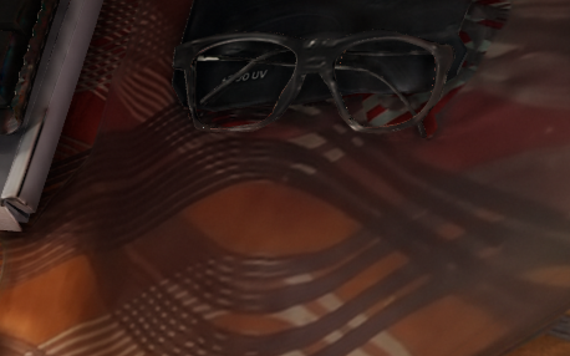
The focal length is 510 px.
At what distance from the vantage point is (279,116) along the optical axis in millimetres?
264

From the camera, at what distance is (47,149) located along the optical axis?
0.279 m

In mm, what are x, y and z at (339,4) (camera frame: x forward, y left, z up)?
(286, -31, 98)

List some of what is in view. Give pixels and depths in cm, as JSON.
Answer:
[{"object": "eyeglasses", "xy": [247, 90], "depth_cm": 26.6}]

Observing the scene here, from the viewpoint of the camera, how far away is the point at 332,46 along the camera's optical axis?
257 millimetres

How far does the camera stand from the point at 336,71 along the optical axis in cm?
27.3

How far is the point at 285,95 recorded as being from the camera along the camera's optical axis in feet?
0.865

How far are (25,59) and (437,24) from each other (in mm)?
218

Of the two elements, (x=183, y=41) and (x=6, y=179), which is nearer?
(x=6, y=179)

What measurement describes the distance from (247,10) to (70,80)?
108 millimetres

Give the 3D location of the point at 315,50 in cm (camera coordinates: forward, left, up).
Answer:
(25.8, -1.6, 6.5)

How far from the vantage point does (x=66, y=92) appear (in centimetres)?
29.1

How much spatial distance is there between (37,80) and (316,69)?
0.497 ft

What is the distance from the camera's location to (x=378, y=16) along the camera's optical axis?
0.280 meters

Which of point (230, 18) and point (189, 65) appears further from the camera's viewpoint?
point (230, 18)

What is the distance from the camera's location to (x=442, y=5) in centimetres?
27.7

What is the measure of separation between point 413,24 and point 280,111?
0.292 feet
